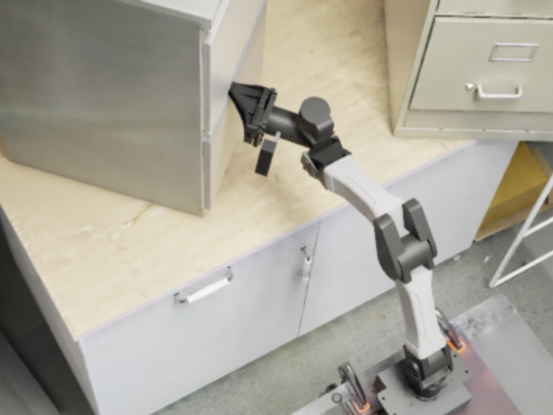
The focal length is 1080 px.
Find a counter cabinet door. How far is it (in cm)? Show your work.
Position in the image: (200, 329)
Opposite edges: (93, 393), (305, 291)
Size in the image = √((305 − 93)² + (393 − 291)²) = 235 px
True size ≈ 60.1 cm
Distance from the camera = focal length × true size ÷ size in the image = 1080 × 60.1 ÷ 235 = 276.2 cm
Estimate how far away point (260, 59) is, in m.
2.41
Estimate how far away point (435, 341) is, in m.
2.07
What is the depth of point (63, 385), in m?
3.11
